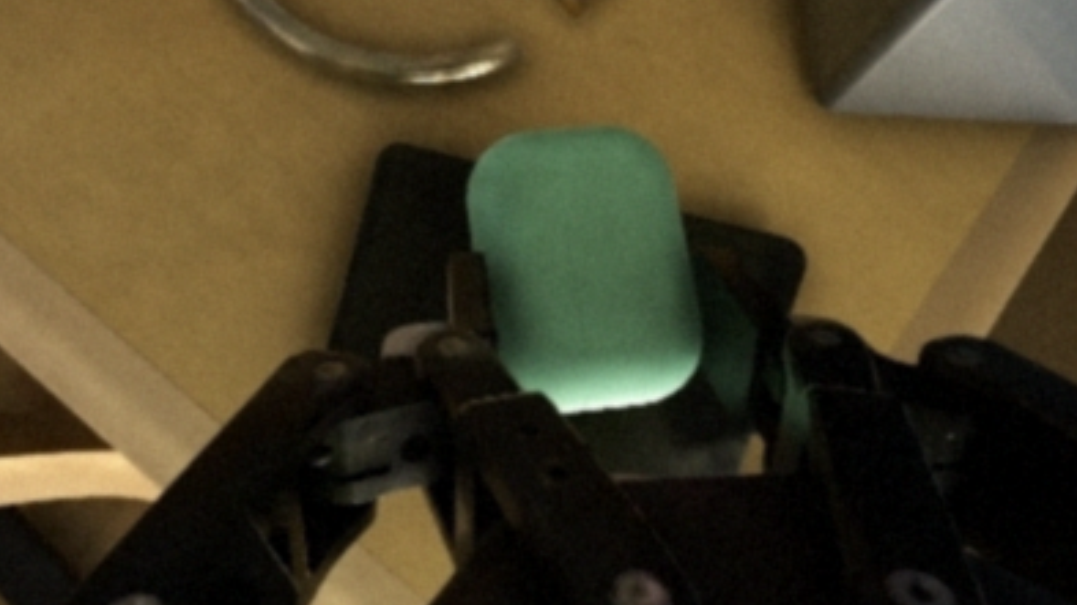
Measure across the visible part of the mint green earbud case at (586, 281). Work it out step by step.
True size ≈ 5.8 cm
Edge pixels: (556, 128), (611, 407)
Size in pixels = √((611 − 556)² + (407 − 128)²) = 284 px
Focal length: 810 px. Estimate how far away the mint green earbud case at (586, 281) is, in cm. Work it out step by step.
Depth = focal length × true size ÷ size in pixels = 810 × 5.8 ÷ 284 = 16.5 cm
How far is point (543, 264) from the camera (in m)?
0.16
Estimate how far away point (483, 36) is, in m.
0.26
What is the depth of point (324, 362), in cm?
12.2
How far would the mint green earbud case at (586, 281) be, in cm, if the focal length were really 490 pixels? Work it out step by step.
Depth = focal length × true size ÷ size in pixels = 490 × 5.8 ÷ 284 = 10.0 cm
